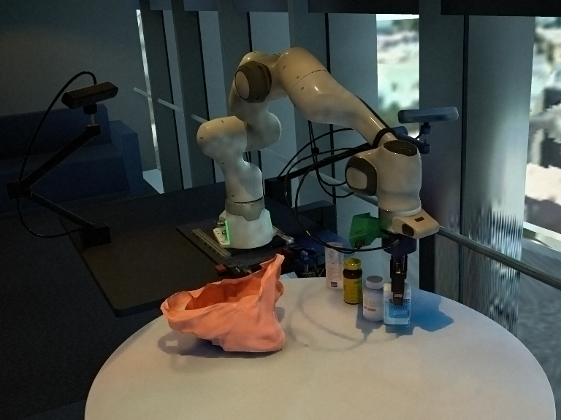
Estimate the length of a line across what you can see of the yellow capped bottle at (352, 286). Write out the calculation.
Physical size ≈ 8.9 cm
Edge pixels: (352, 269), (352, 304)
Size in pixels = 304 - 269 = 35 px
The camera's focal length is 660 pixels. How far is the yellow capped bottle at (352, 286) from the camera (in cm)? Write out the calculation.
Depth = focal length · physical size / size in pixels = 660 · 8.9 / 35 = 167.8 cm
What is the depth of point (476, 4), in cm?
211.5
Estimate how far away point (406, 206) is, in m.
1.34
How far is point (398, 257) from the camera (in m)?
1.39
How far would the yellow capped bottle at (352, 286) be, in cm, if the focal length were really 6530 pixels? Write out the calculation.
Depth = focal length · physical size / size in pixels = 6530 · 8.9 / 35 = 1660.5 cm
